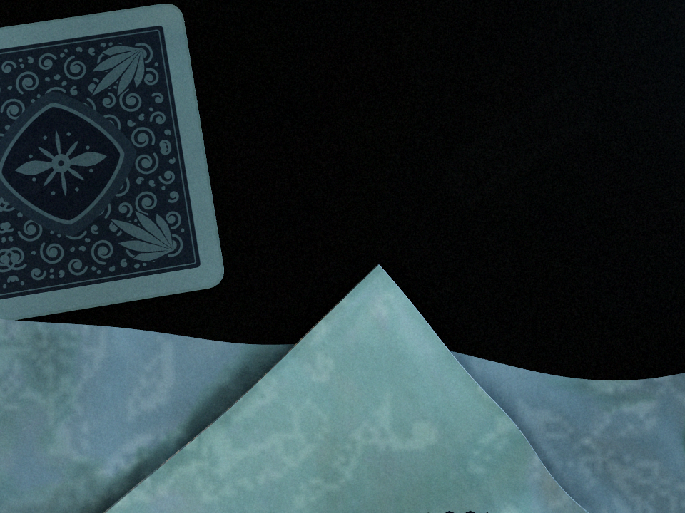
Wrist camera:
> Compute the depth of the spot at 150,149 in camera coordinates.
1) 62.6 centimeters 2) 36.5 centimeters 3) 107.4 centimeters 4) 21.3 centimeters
4)
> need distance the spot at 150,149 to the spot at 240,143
1.9 centimeters
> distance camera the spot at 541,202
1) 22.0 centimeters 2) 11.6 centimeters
1)
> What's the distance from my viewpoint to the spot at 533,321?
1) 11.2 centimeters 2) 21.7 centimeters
2)
